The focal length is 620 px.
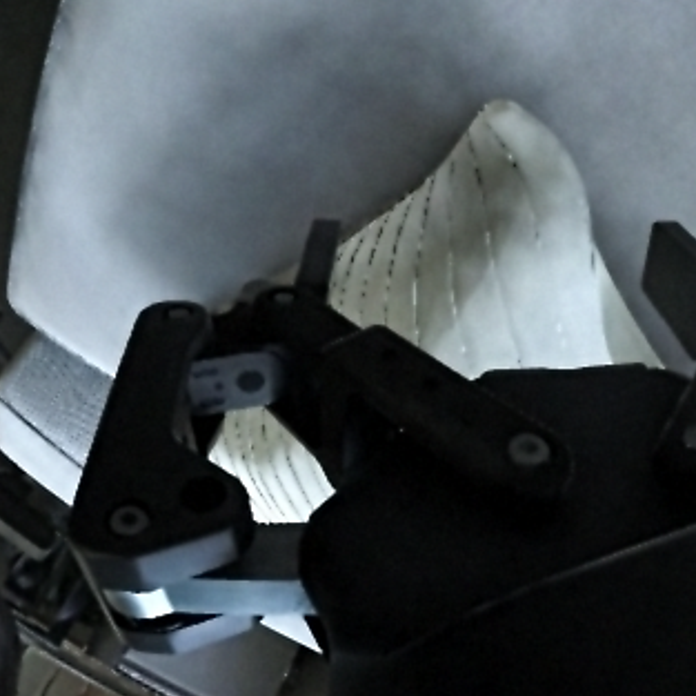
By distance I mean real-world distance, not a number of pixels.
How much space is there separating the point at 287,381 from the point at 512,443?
0.184 ft

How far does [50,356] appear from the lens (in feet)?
1.875

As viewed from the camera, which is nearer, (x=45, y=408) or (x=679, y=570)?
(x=679, y=570)

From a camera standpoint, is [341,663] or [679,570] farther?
[341,663]

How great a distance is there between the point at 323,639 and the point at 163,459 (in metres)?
0.032

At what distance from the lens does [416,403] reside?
8.3 centimetres

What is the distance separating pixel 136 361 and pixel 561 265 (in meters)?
0.121

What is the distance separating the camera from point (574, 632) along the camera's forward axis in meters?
0.040

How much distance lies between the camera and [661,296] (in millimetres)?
146

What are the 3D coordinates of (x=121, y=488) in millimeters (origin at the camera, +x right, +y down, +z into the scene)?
(-28, 19, 74)

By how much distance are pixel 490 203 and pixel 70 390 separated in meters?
0.519

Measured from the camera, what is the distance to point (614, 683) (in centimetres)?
3.5

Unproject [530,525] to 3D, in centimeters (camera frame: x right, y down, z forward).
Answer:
(2.2, 2.3, 7.4)

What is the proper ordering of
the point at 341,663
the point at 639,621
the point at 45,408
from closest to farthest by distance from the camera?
the point at 639,621
the point at 341,663
the point at 45,408

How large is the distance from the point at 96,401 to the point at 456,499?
57.0cm

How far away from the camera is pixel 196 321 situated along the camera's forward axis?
4.19 inches

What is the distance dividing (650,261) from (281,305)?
10.2 centimetres

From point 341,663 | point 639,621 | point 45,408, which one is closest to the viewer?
point 639,621

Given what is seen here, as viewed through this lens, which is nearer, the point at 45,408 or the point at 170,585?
the point at 170,585

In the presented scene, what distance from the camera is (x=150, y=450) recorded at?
0.080 metres

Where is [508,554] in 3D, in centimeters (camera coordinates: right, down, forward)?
(1.9, 2.6, 7.0)

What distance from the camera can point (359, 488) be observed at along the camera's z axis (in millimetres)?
81

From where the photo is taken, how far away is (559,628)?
0.041 metres
